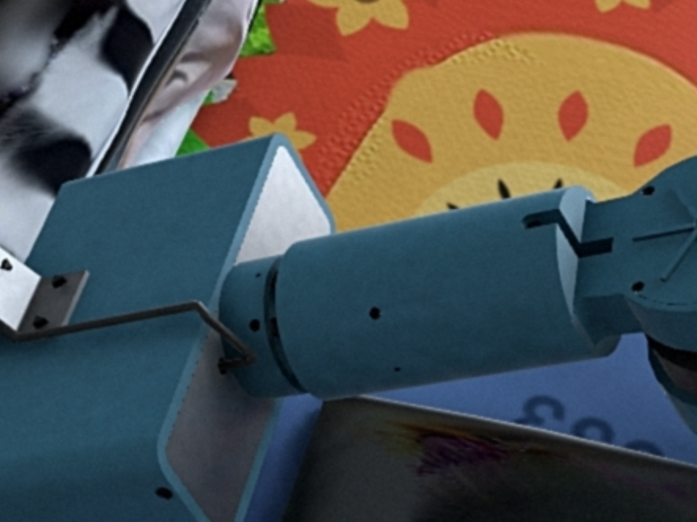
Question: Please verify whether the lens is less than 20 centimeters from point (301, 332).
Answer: no

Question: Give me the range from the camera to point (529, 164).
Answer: Looks like 91.0 centimeters.

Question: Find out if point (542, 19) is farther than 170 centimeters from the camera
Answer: no

